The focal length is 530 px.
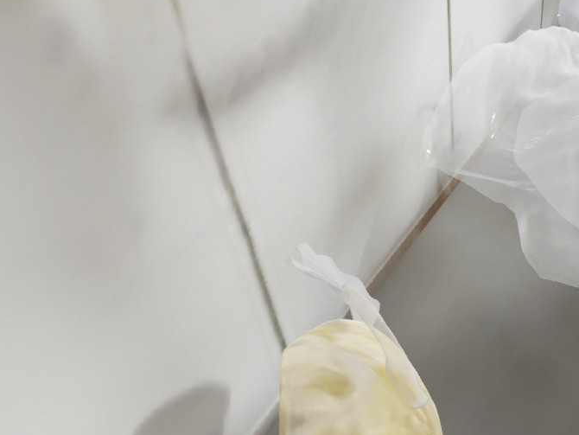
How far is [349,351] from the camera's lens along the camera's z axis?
0.214m

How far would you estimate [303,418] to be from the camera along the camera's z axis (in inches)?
7.48

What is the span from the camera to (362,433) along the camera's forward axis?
183mm

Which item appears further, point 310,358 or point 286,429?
point 310,358

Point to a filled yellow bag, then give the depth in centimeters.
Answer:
(365, 406), 19.1 centimeters

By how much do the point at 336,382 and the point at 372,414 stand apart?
0.059 feet

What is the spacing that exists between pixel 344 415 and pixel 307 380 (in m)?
0.021

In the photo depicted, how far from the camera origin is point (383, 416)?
0.190m

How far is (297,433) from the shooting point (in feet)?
0.612

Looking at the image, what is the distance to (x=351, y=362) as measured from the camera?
0.207 meters

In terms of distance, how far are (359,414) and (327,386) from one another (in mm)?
16

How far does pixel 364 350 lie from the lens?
0.709 ft

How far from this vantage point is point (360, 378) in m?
0.201

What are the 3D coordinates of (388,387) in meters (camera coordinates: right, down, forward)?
(0.039, 0.067, 0.201)

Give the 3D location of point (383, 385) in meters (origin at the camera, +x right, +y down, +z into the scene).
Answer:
(0.036, 0.066, 0.201)

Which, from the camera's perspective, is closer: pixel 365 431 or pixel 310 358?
pixel 365 431
